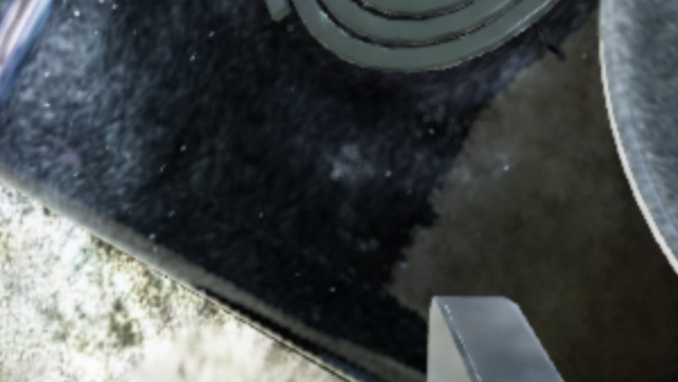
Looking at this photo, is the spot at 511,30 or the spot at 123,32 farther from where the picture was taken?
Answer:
The spot at 123,32
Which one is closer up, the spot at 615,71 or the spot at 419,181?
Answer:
The spot at 615,71
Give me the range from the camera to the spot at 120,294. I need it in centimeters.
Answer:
Approx. 62.2 cm
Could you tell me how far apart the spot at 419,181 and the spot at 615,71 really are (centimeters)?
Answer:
Approx. 10.6 cm
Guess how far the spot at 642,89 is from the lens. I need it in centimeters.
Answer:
Approx. 40.3 cm
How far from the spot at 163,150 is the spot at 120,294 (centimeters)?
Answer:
Approx. 8.3 cm
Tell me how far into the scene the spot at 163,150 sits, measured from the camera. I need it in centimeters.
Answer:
Approx. 56.3 cm
